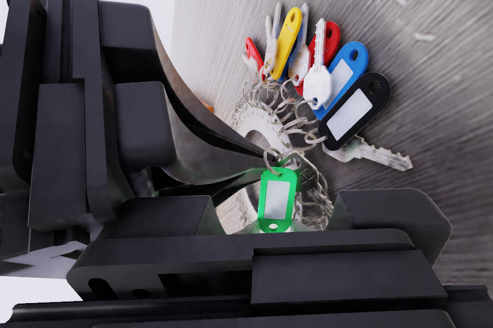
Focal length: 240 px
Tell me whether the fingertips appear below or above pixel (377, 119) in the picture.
Below.

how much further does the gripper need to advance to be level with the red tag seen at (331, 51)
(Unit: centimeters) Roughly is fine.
4 centimeters.

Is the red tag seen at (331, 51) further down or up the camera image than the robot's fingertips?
Up.

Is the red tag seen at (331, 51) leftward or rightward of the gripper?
Right.

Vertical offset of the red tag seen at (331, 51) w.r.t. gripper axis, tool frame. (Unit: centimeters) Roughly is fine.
Up 10 centimeters.

